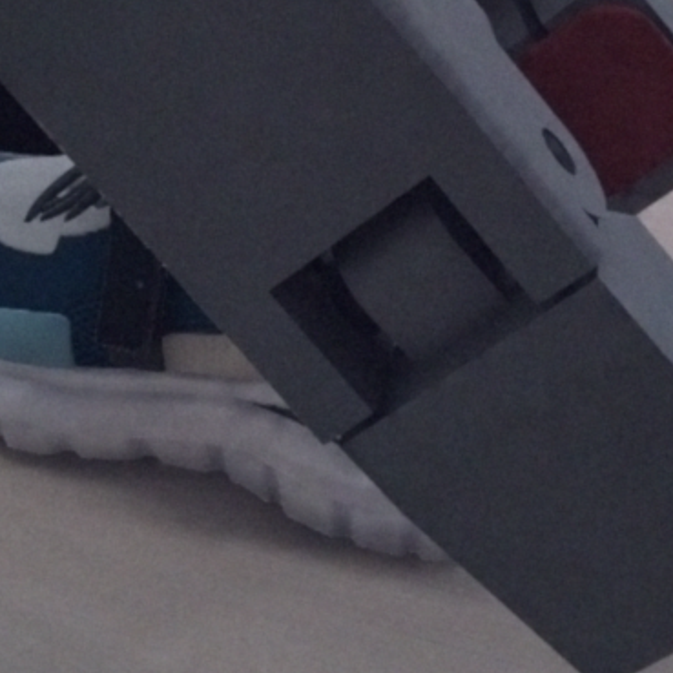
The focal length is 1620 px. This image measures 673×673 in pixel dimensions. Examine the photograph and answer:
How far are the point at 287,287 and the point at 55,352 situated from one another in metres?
0.27

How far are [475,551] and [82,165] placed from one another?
6.0cm

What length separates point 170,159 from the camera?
15.9 cm

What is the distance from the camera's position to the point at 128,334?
0.40m

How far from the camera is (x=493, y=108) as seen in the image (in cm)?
15.6

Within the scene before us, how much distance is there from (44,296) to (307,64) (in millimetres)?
282

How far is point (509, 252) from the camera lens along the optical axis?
0.516 feet

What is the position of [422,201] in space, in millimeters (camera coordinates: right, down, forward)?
(9, -14, 165)

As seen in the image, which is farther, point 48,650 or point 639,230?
point 48,650

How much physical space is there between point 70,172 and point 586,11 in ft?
0.72

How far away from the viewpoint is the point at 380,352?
0.582 feet

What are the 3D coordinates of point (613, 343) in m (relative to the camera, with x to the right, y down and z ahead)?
(0.028, 0.001, 0.161)

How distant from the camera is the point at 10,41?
157 millimetres

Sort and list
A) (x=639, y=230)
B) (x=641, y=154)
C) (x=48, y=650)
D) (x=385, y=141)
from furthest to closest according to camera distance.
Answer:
1. (x=48, y=650)
2. (x=641, y=154)
3. (x=639, y=230)
4. (x=385, y=141)

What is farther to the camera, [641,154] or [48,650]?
[48,650]

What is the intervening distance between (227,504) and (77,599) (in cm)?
4.8

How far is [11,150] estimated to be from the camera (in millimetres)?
1653

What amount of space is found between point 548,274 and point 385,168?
0.02 m

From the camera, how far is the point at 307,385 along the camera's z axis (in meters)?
0.17

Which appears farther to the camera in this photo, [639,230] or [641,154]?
[641,154]

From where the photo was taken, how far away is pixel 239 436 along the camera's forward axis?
0.42 meters

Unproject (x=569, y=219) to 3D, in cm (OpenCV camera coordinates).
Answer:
(2.3, -1.1, 15.6)

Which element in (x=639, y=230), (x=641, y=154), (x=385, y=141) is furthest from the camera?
(x=641, y=154)
